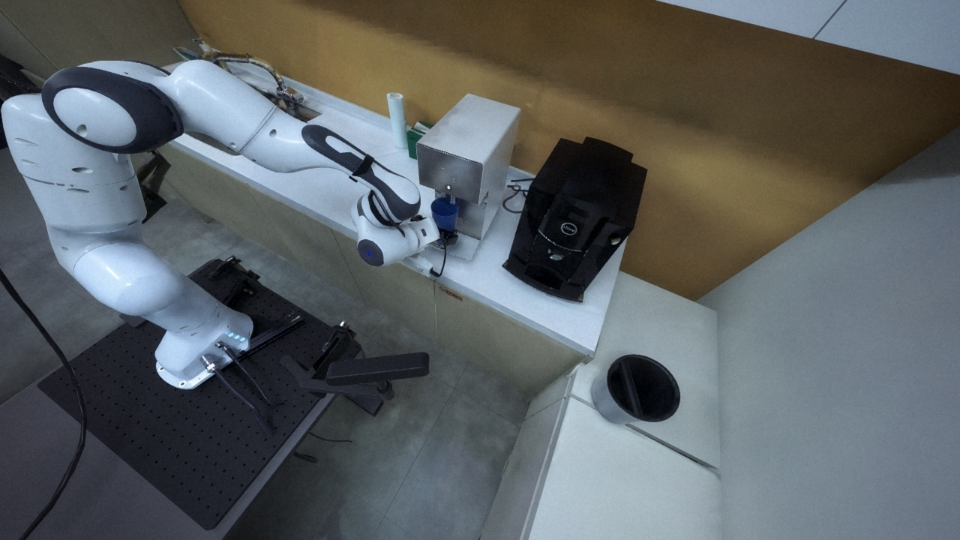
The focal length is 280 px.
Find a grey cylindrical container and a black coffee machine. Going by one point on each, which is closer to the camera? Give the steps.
Grey cylindrical container: pixel (607, 406), depth ≈ 79.5 cm
Black coffee machine: pixel (591, 200), depth ≈ 68.9 cm
Depths: 68.9 < 79.5
Closer: black coffee machine
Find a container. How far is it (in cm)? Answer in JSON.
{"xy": [660, 393], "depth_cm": 77.4}
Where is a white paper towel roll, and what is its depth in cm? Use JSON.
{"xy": [396, 120], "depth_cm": 118.9}
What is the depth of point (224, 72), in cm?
44.7
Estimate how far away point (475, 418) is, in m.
1.458
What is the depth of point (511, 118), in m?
0.795
